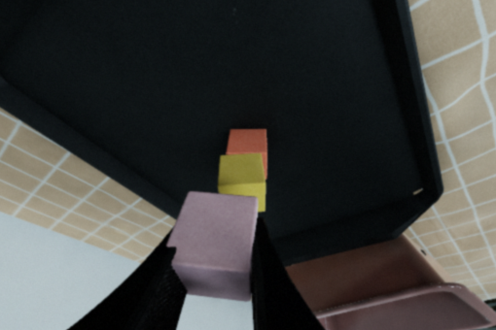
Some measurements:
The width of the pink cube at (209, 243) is 0.03 m.
